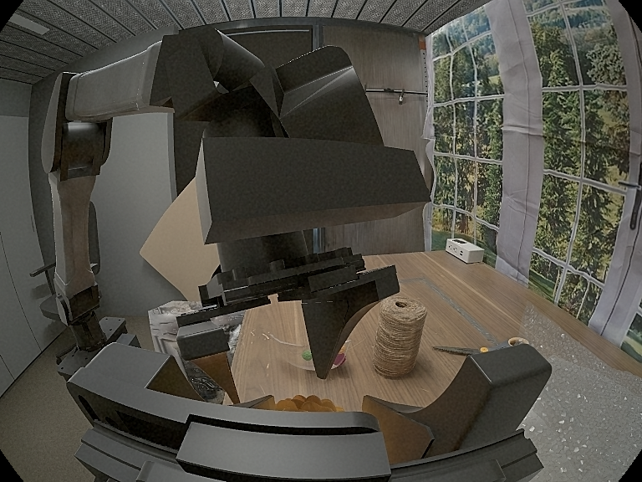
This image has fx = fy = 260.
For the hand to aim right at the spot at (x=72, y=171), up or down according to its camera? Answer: up
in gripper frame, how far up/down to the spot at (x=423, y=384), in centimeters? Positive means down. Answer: 16.2
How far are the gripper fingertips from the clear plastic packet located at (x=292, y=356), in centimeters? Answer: 22.9
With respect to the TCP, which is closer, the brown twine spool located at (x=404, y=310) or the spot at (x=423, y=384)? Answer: brown twine spool located at (x=404, y=310)
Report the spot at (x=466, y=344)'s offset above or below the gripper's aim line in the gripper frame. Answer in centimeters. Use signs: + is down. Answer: 15.9
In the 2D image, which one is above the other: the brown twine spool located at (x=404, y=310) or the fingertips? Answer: the brown twine spool located at (x=404, y=310)
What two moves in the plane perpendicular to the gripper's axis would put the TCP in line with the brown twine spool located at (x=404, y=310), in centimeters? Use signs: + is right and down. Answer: 11.5, 5.2
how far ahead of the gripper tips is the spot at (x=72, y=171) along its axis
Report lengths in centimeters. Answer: 15.0
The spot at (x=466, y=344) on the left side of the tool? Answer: no
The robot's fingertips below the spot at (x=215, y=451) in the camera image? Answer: no
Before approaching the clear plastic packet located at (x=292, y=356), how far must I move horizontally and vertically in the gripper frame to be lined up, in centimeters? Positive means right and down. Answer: -3.8, 12.5
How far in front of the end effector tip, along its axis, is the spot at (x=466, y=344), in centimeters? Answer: 22.7
